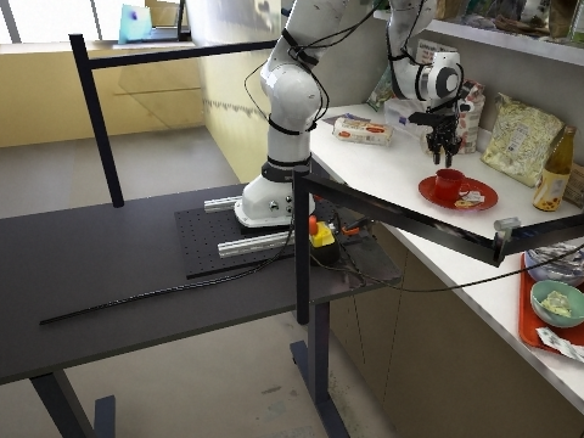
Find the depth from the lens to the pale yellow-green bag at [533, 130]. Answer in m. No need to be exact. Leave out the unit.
1.4
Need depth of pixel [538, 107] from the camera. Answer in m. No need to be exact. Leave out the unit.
1.4
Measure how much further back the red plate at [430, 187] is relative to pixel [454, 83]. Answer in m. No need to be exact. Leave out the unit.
0.2
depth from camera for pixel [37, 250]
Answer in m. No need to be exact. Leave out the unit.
1.1
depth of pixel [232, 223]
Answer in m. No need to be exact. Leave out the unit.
1.2
